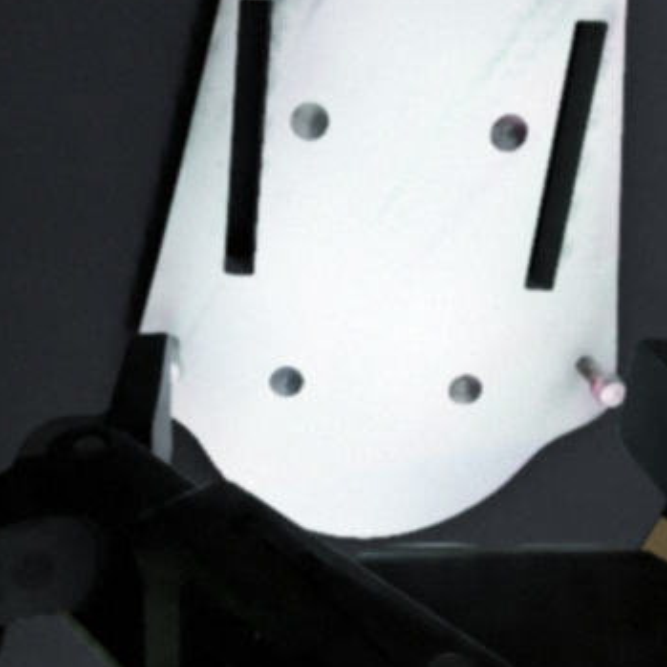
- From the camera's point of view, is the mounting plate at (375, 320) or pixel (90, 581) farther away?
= mounting plate at (375, 320)
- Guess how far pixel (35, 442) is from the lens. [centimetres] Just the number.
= 11.8
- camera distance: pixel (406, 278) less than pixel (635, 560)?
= No.
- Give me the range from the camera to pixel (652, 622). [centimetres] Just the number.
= 8.9
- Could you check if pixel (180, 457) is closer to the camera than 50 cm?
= Yes.
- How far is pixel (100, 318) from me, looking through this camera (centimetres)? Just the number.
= 32.7
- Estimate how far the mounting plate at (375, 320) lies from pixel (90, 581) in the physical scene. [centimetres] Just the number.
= 21.8
